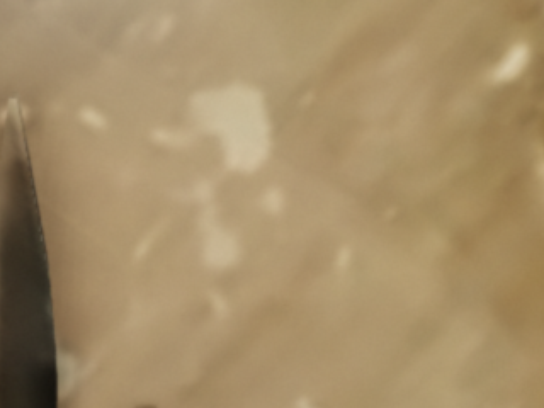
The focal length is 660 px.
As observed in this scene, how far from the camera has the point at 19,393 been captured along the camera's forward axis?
96 millimetres

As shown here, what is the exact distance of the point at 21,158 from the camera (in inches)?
3.34

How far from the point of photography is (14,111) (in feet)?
0.271

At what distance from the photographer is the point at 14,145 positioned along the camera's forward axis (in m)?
0.084

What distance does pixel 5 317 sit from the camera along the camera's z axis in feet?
0.299

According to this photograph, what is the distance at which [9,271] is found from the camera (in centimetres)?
8.9

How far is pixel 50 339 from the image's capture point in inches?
3.72

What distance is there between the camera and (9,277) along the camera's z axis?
8.9cm

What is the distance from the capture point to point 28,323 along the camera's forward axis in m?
0.093
